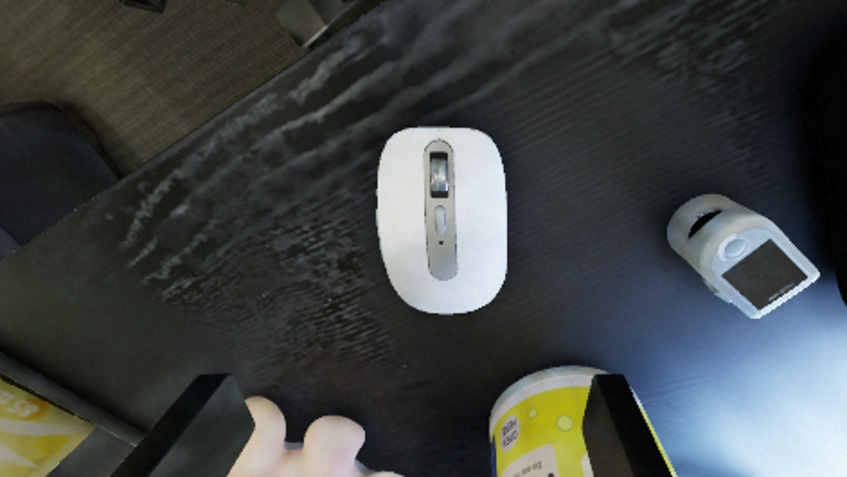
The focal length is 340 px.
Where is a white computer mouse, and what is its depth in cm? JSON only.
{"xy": [448, 204], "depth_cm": 14.6}
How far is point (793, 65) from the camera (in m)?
0.147
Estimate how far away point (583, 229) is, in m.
0.182
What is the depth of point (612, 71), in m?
0.148
